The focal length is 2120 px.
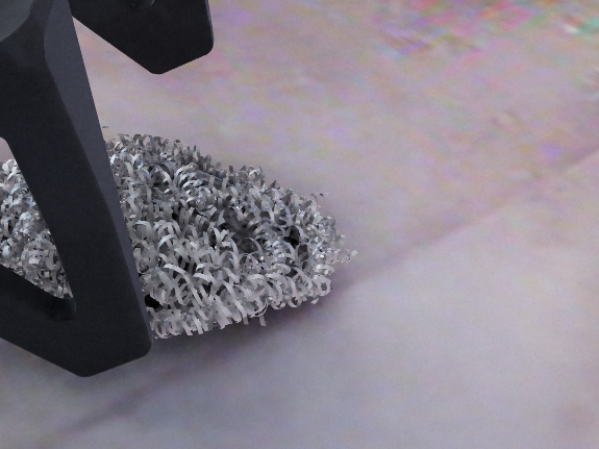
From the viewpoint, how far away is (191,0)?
16.60 inches

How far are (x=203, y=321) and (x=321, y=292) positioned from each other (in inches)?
0.92

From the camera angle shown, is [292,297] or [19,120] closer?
[19,120]

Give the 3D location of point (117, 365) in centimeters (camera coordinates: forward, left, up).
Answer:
(35.7, 3.1, -2.4)

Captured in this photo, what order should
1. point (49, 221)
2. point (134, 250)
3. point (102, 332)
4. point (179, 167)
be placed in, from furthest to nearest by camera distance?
point (179, 167)
point (134, 250)
point (102, 332)
point (49, 221)

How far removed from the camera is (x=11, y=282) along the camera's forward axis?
0.348 m

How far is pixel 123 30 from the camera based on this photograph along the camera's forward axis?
0.427 meters

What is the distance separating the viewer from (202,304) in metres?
0.377

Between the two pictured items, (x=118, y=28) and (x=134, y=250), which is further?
(x=118, y=28)

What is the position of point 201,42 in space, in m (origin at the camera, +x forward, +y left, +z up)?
(0.428, 0.020, 0.037)

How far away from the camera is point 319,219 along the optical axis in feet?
1.321

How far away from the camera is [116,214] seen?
13.22 inches

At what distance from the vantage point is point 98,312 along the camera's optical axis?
347 millimetres

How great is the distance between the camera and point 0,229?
1.279 feet

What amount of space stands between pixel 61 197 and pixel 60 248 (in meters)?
0.014

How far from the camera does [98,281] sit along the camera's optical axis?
34.2 centimetres

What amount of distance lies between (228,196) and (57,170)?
8.2 cm

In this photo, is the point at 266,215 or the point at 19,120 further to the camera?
the point at 266,215

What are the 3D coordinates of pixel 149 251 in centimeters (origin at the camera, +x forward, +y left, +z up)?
(38.1, 2.7, -0.5)

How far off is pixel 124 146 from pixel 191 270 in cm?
4.2

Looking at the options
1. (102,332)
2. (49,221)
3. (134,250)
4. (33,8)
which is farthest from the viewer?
(134,250)
